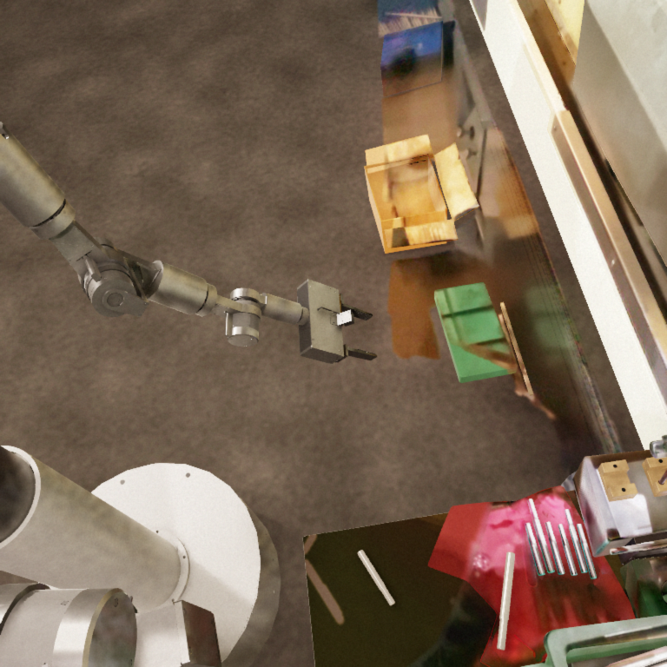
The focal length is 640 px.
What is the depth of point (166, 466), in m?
1.539
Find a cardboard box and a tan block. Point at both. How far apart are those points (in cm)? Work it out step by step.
Cardboard box: pixel (418, 197), depth ~ 219.8 cm
Tan block: pixel (618, 489), depth ~ 81.4 cm
Difference in the image plane ~ 66.6 cm
Depth difference = 219.8 - 81.4 = 138.4 cm
Distance = sqrt(difference in the image plane**2 + depth difference**2) = sqrt(66.6**2 + 138.4**2) = 153.6 cm
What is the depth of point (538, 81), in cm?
120.5
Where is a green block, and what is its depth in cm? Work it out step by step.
Pixel: (470, 338)
Edge pixels: (446, 340), (500, 324)
Size in the image = sqrt((500 - 446)**2 + (340 - 324)**2) = 56 px
Physical size ~ 14.6 cm
Depth = focal length * physical size / size in the image = 640 * 14.6 / 56 = 166.9 cm
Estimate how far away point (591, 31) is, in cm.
103.0
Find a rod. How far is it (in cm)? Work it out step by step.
Pixel: (508, 564)
Edge pixels: (500, 649), (510, 552)
Size in the image = sqrt((510 - 500)**2 + (649 - 552)**2) = 98 px
Physical size ~ 12.4 cm
Depth = focal length * physical size / size in the image = 640 * 12.4 / 98 = 81.0 cm
